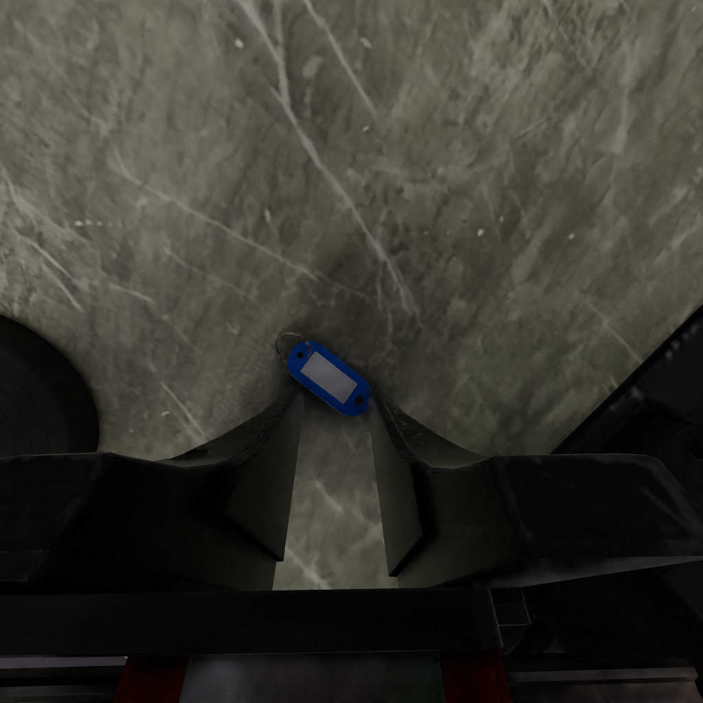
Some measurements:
Query: Not the pixel distance, the real one: how far is the blue keyring tag seen at (331, 376) from pixel (576, 336)?
Result: 5.1 inches
Query: What is the distance between the camera and pixel (638, 199)?
Result: 5.6 inches
Query: How far away does the blue keyring tag seen at (331, 376) sit from the point where this was shot?
Result: 6.1 inches
Query: what is distance between pixel (638, 199) and pixel (360, 418)
Result: 6.7 inches
